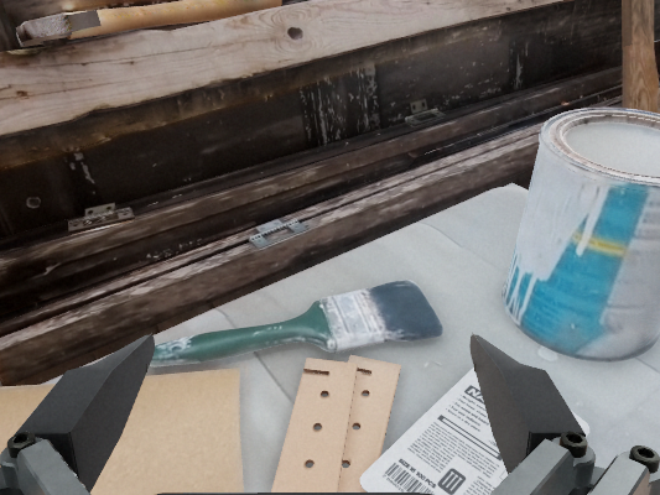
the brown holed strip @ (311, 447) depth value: 30 centimeters
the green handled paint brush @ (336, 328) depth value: 37 centimeters
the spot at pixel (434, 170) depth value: 92 centimeters
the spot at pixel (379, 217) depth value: 83 centimeters
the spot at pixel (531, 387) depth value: 14 centimeters
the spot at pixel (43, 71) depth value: 60 centimeters
